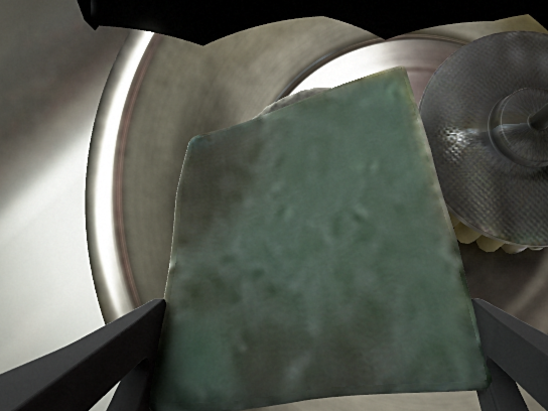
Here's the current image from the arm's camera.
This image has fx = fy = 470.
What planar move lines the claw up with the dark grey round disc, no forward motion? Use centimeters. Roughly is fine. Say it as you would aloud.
Seven centimetres right, three centimetres up.
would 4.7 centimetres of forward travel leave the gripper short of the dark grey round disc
Yes.
